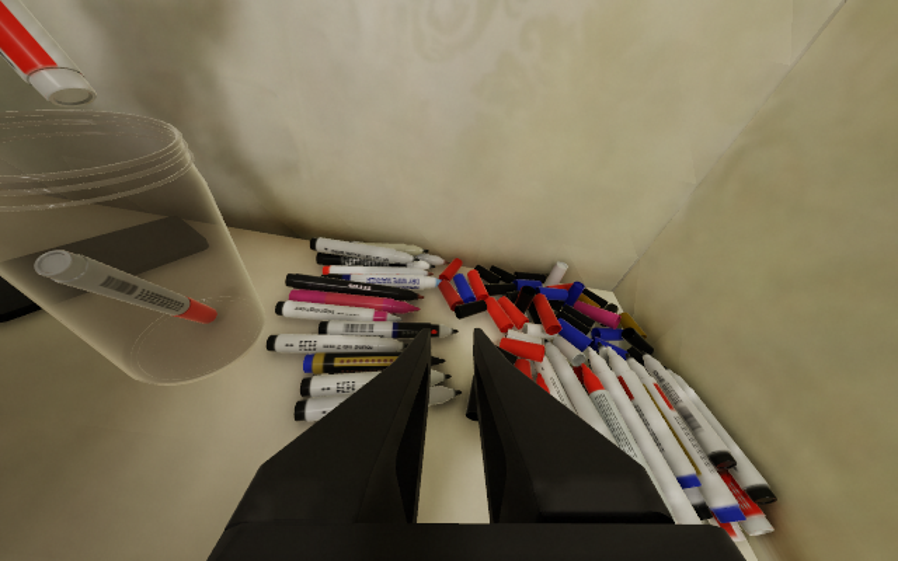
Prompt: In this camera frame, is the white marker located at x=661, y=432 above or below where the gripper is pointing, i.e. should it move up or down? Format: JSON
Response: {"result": "down"}

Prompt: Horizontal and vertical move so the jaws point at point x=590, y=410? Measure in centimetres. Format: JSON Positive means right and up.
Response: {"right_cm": 11.6, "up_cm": -12.6}

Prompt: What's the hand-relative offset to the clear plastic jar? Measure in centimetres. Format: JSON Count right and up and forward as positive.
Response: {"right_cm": -16.9, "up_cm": 1.5, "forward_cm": 4.5}

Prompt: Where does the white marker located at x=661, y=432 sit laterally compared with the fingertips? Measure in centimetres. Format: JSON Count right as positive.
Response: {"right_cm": 16.7}

